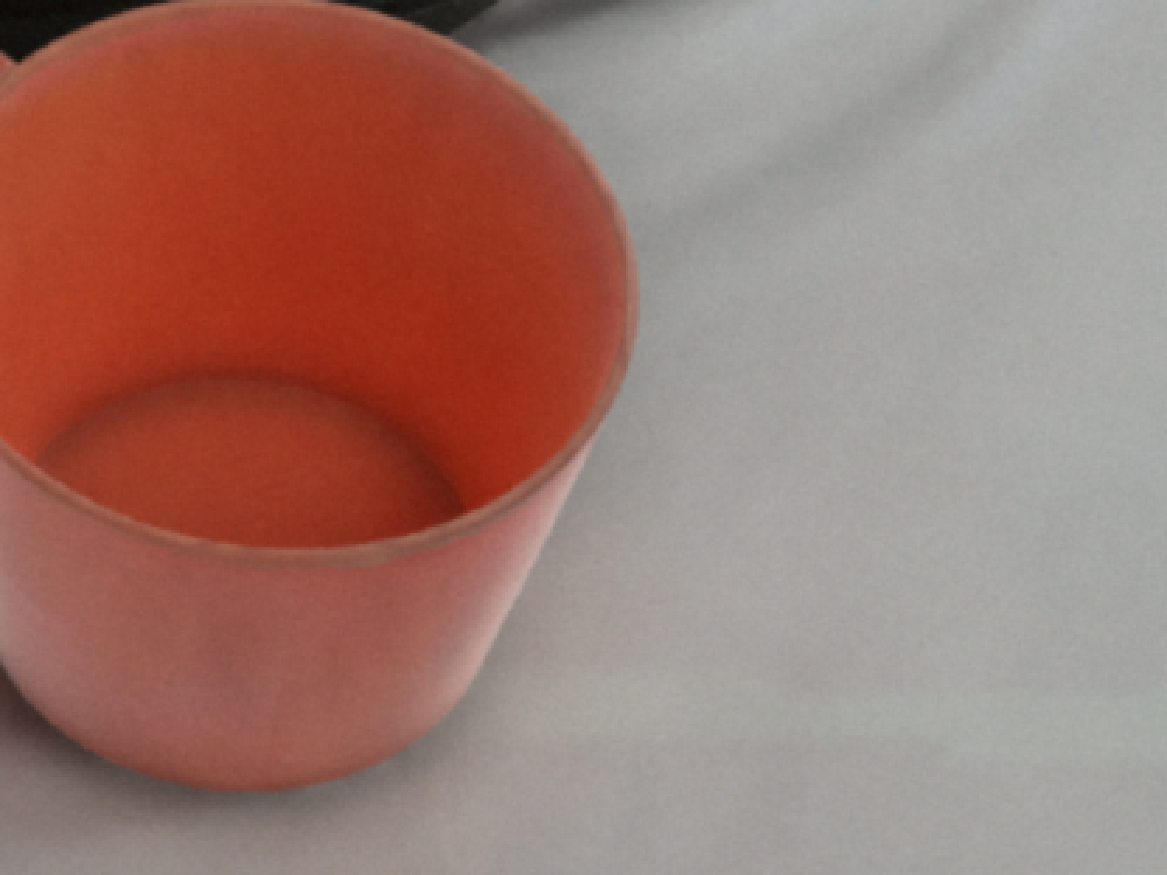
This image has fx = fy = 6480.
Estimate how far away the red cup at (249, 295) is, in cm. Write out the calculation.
Physical size ~ 6.4 cm
Edge pixels: (126, 11), (435, 723)
Size in pixels = sqrt((435 - 126)**2 + (723 - 11)**2) = 776 px
Depth = focal length * physical size / size in pixels = 6480 * 6.4 / 776 = 53.4 cm
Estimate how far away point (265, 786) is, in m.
0.534
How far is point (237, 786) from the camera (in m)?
0.533
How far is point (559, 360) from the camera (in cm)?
53.2
